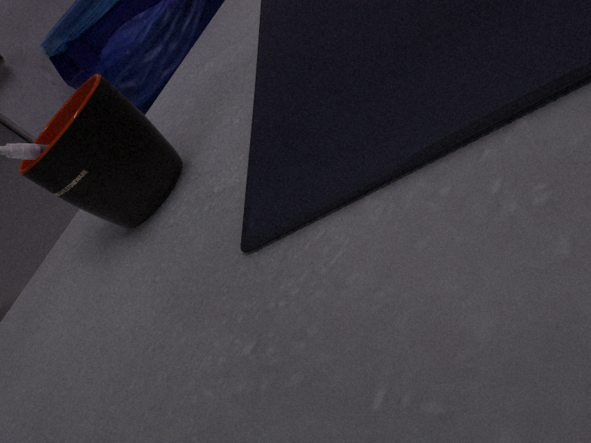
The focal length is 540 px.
Question: the depth at pixel 293,32? Tell me briefly.
Answer: Around 0.345 meters.

Question: How far into the scene is pixel 139,126, counting from the camera? Tell me briefly.
Answer: About 0.378 meters.

Question: What is the distance between the camera and the white marker at pixel 16,151? Tell me briefly.
Answer: I'd estimate 0.335 meters.

Question: Of pixel 392,284 and pixel 357,138, which sits deeper in the scene? Tell me briefly.
Answer: That would be pixel 357,138.

Question: is pixel 69,410 nearer to camera compared to pixel 391,320
(yes/no)
Answer: No.

